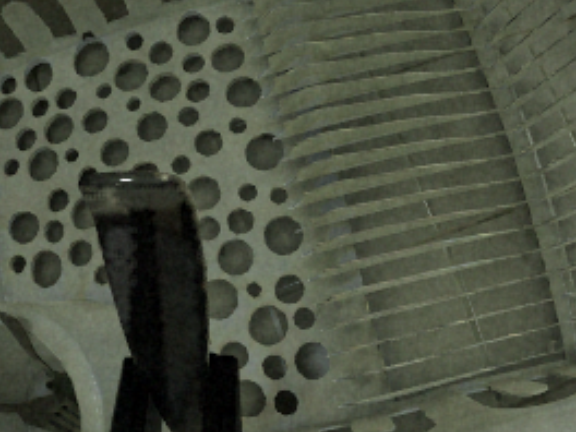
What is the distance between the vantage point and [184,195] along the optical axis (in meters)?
0.076

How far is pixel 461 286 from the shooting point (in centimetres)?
37.4

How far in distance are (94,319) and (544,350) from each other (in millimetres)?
264

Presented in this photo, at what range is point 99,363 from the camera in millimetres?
287

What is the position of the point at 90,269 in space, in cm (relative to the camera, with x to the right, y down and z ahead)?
(-12.3, 3.3, 38.4)

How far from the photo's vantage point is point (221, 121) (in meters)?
0.399

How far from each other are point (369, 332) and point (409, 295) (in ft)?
0.125

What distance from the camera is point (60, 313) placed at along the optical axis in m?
0.304

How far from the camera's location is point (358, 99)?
0.408 meters

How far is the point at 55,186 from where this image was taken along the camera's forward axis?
0.400m

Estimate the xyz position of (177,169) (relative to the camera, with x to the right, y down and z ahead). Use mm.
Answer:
(-71, -31, 409)

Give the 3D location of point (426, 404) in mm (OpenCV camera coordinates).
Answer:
(77, 102, 333)

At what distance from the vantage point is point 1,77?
1.393ft

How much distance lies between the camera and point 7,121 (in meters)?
0.432
